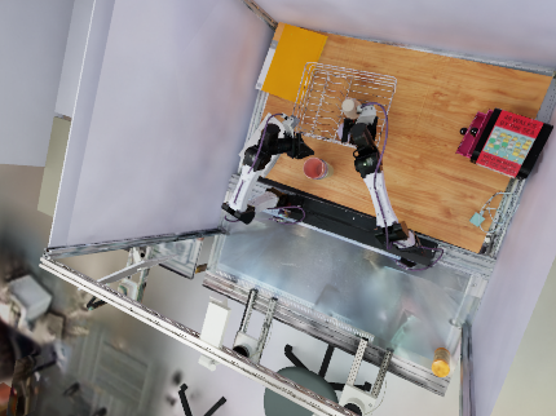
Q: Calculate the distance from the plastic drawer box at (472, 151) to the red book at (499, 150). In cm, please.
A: Around 11 centimetres
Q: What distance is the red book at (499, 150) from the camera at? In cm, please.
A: Around 150 centimetres
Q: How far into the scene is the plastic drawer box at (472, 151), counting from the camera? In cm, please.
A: Around 160 centimetres
